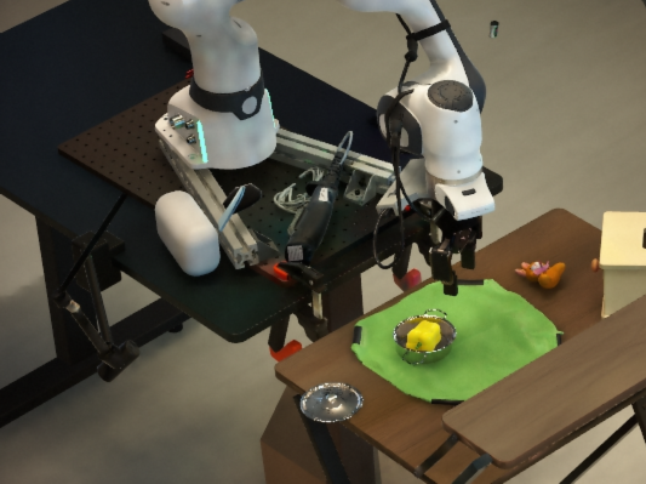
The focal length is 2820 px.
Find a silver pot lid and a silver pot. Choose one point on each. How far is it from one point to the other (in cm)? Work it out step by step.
Silver pot lid: pixel (348, 403), depth: about 435.4 cm
Silver pot: pixel (445, 334), depth: about 447.4 cm
Offset across the image: about 18.4 cm
Depth offset = 447.4 - 435.4 = 12.0 cm
Distance = sqrt(offset across the image^2 + depth offset^2) = sqrt(18.4^2 + 12.0^2) = 22.0 cm
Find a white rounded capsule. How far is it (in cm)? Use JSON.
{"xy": [177, 212], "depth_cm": 457.3}
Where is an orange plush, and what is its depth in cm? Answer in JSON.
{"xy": [538, 272], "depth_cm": 456.0}
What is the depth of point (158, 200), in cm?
462.1
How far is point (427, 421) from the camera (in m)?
4.313
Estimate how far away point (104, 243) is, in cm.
461.0
